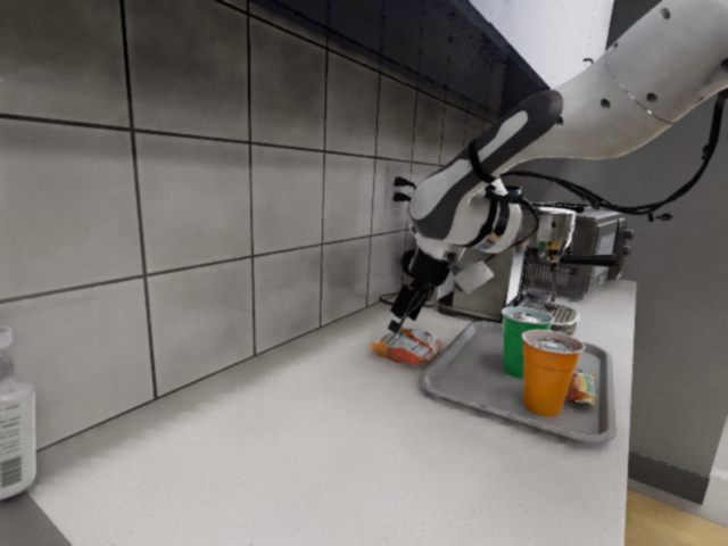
Which of pixel (138, 108) and the white orange snack bag @ (406, 345) is at the front, depth-wise? Reply in plain English.
Pixel (138, 108) is closest.
The drip tray grid @ (573, 314) — depth? Reply in plain English.
It's roughly 102.2 cm from the lens.
From the drip tray grid @ (573, 314), how far is the orange plastic cup @ (551, 380)? Reply in plain English.
I'd say 47.0 cm.
Pixel (619, 173) — depth? Reply in plain English.
Estimated at 159.2 cm.
Estimate depth: the orange plastic cup @ (551, 380). Reply in plain English.
It's roughly 62.2 cm from the lens.
Give the range difference of pixel (714, 216) relative to pixel (271, 192). Reply in plain English.
68.8 cm behind.
